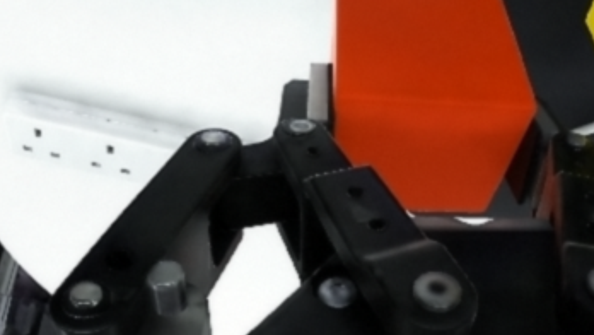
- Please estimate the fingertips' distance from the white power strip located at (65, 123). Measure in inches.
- 11 in, roughly.
